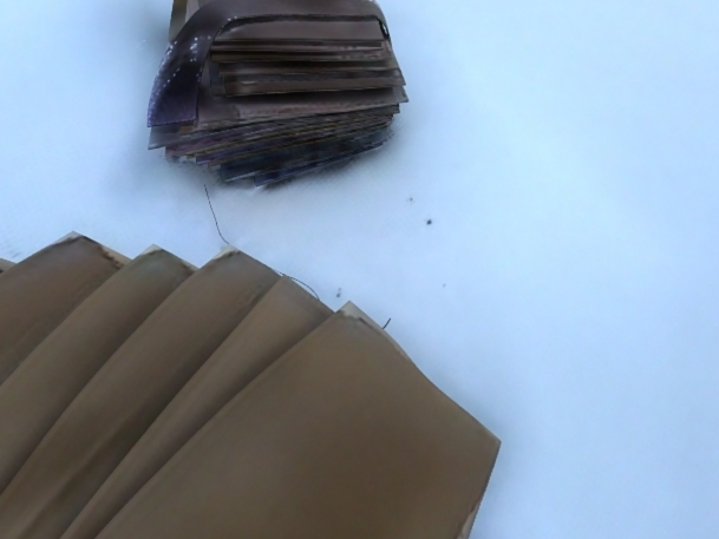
I'm trying to figure out how much farther back pixel column 713, row 263 is than pixel column 150, row 405. Any idea? about 114mm
I'm trying to figure out how much farther back pixel column 680, row 64 is than pixel column 717, row 231. Any idea? about 94mm
I'm trying to figure out how much farther back pixel column 344, row 170 is than pixel column 201, row 132. Any idea? about 42mm
What's the depth to pixel column 713, row 339? about 193mm
How far would I have to move to get from pixel column 717, row 231 to pixel column 201, row 132 in a straight line? about 250mm
